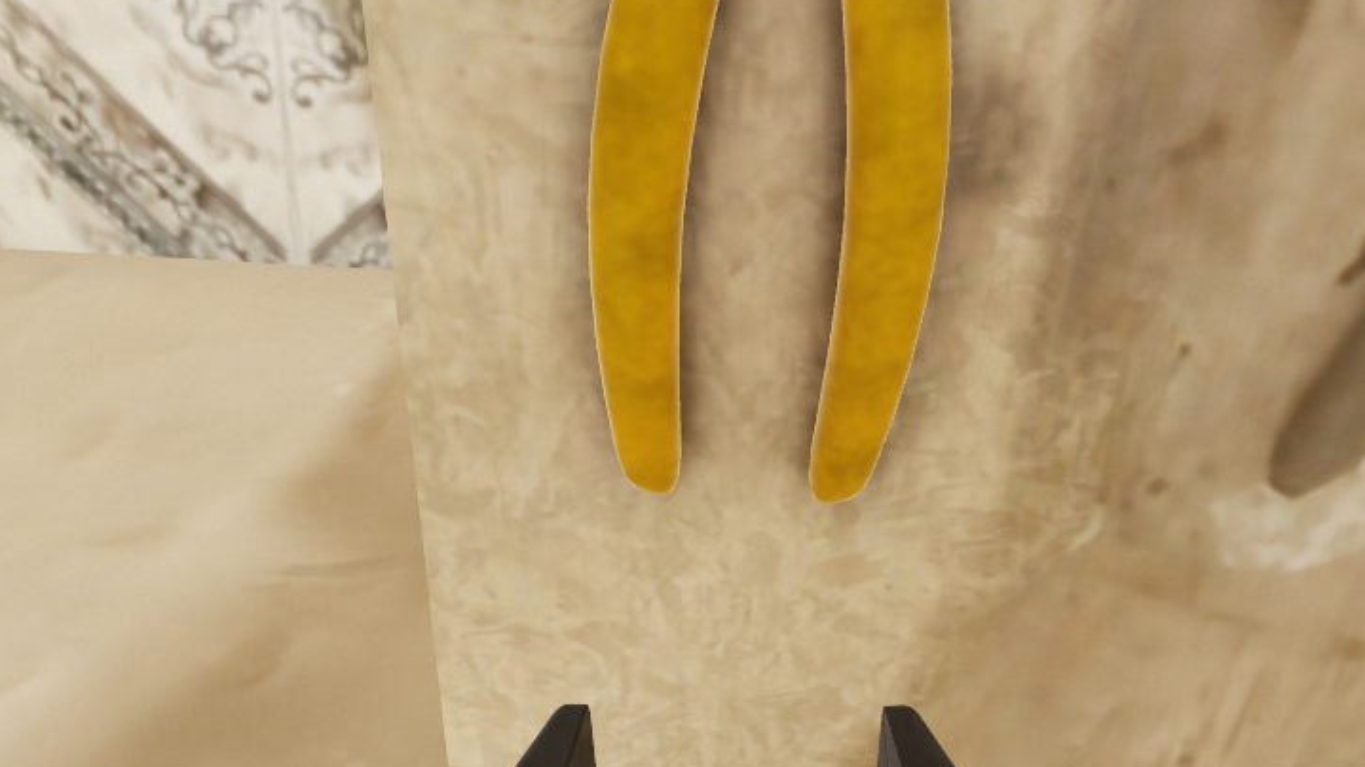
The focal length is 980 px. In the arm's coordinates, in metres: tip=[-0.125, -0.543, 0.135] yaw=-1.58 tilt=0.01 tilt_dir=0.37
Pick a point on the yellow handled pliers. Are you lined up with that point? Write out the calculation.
Yellow handled pliers: at (887, 112)
Spot straight below the gripper: (741, 359)
Offset right in the image: about 0.022 m
Offset up in the image: about 0.051 m
Image right, in the arm's axes = (cos(yaw), sin(yaw)) = (cos(-1.58), sin(-1.58)) = (-0.009, -1.000)
Image up, in the arm's axes = (-sin(yaw), cos(yaw)) = (1.000, -0.009)
Move = offset right * image right + offset up * image up = 0.022 * (-0.009, -1.000) + 0.051 * (1.000, -0.009) = (0.051, -0.022) m
Goal = tip + move = (-0.125, -0.543) + (0.051, -0.022) = (-0.074, -0.565) m
Length of the move = sqrt(0.051^2 + (-0.022)^2) = 0.056 m
Lined up (within 0.02 m)? 0.056 >= 0.02, so no
